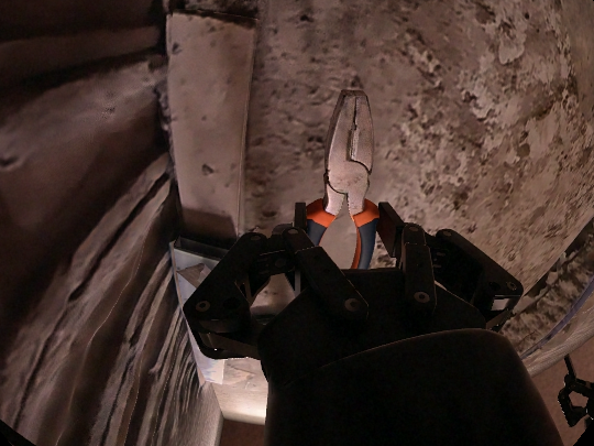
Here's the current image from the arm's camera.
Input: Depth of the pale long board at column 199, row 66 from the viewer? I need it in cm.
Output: ~20.7 centimeters.
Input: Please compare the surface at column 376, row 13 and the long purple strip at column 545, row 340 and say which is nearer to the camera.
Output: The surface at column 376, row 13.
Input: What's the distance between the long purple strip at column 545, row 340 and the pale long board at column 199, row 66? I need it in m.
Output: ~1.643 meters.
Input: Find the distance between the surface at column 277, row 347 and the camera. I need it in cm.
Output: ~6.9 centimeters.
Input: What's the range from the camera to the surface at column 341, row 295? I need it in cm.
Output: ~7.9 centimeters.
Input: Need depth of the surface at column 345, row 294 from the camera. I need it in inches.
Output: ~3.1 inches.
